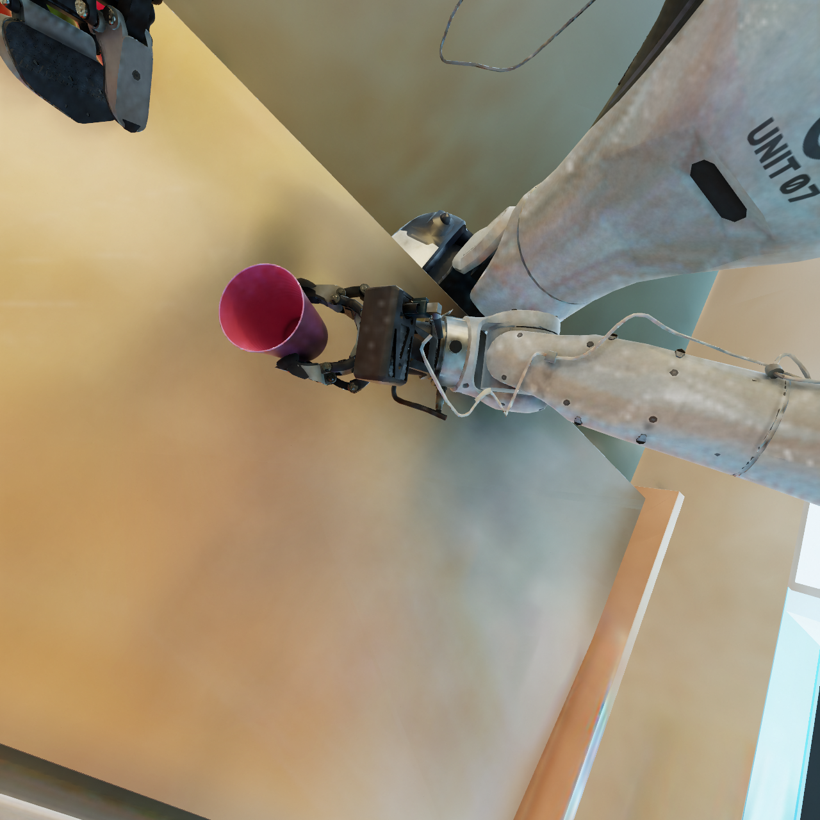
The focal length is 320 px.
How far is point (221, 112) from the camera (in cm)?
54.4
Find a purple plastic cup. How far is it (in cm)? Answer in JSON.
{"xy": [268, 315], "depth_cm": 32.8}
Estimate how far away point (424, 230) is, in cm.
111.6
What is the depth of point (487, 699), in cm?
63.0
